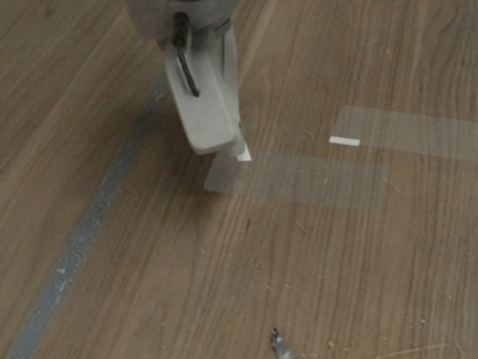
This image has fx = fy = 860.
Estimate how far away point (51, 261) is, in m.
0.711
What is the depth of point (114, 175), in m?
0.790
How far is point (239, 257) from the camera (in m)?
0.709
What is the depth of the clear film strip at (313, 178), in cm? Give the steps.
Actual span ≈ 15.2 cm
Endpoints: (211, 164), (387, 189)
Span in pixels = √((387 - 211)² + (189 - 164)²) = 178 px
Distance = focal length · actual span / span in pixels = 860 · 15.2 / 178 = 73.4 cm
